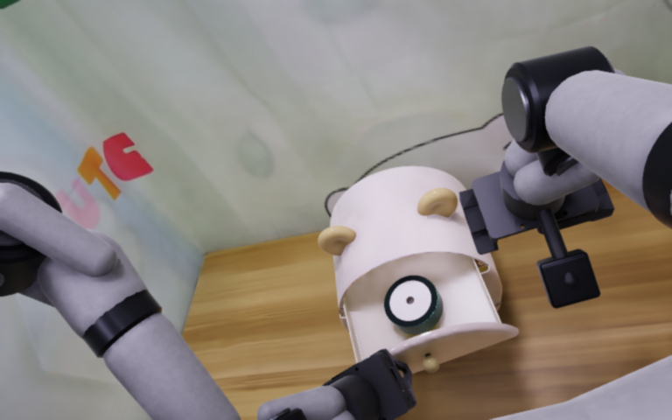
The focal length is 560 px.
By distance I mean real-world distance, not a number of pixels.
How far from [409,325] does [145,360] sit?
353 millimetres

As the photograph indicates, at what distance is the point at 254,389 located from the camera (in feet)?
3.145

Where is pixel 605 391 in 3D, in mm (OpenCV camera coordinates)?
(69, 47, 144)

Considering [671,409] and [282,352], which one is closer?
[671,409]

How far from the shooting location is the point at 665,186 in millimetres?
234

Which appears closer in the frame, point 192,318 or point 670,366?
point 670,366

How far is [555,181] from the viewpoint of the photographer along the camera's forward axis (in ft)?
1.445

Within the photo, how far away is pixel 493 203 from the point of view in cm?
54.0

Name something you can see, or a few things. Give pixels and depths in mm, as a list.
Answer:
- green ribbon spool (411,310): 707 mm

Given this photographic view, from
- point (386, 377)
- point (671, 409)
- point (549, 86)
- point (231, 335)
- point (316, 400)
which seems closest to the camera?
point (671, 409)

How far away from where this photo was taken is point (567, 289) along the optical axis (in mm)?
485

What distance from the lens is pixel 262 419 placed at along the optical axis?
0.511 meters

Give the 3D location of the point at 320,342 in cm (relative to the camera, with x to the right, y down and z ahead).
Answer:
(-2.7, 23.0, 96.8)

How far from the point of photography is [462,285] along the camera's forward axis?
728mm

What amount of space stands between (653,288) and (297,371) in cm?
56.7

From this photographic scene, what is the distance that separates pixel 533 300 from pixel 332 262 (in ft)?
1.234

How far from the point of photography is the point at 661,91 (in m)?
0.268

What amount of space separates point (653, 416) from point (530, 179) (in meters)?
0.354
